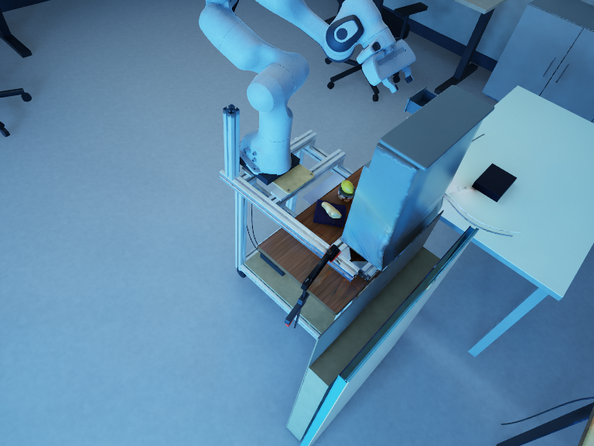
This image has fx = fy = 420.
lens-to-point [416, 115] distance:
1.1 metres
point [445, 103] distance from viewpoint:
1.2 metres
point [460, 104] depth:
1.2 metres
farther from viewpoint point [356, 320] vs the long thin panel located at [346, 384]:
Point [356, 320]
